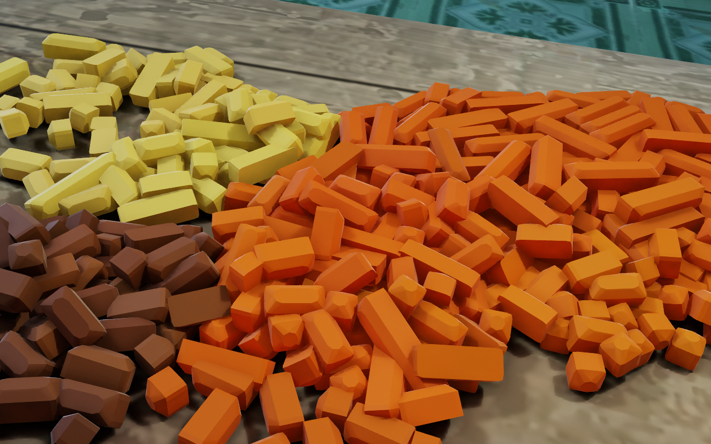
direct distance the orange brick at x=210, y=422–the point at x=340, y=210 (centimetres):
7
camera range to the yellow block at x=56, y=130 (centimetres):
24
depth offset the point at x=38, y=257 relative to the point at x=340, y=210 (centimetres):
-3
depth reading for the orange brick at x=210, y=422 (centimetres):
16
